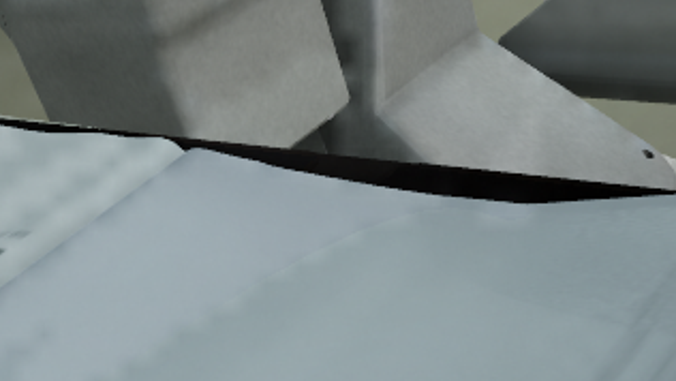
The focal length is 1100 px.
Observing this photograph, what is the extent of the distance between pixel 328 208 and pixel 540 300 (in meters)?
0.078

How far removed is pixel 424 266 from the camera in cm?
22.5

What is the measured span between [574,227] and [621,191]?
0.026m

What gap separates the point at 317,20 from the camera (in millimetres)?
817

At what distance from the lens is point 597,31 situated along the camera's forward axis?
1055 mm

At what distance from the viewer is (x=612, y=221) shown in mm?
213

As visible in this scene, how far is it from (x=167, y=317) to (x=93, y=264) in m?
0.034

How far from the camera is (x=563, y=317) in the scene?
0.617 ft

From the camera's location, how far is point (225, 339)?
0.728 feet

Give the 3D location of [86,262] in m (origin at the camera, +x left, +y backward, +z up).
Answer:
(0.058, -0.265, -0.017)

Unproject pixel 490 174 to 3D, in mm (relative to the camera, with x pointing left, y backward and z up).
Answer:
(-37, -262, 4)

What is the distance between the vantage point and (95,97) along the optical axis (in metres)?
0.788

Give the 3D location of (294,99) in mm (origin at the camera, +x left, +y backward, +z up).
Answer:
(31, -808, 66)

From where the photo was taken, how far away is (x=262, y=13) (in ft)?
2.544

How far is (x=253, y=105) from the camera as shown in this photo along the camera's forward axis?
779mm
